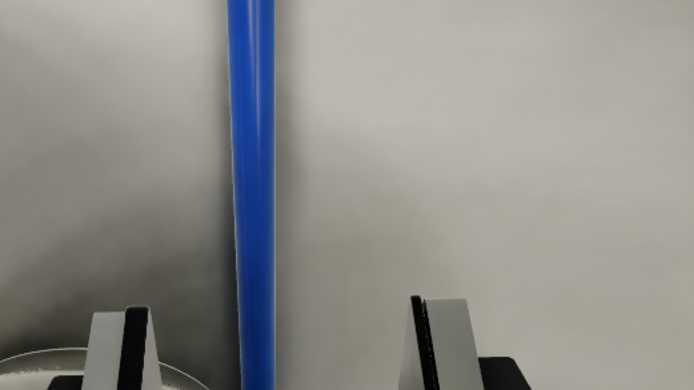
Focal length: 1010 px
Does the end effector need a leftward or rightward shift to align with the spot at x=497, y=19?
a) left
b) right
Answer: b
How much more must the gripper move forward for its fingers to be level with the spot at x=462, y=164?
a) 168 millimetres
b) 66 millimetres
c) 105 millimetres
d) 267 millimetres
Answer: b
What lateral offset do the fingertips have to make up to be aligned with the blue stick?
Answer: Left by 5 millimetres.
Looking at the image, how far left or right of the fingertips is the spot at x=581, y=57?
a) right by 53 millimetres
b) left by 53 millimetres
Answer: a
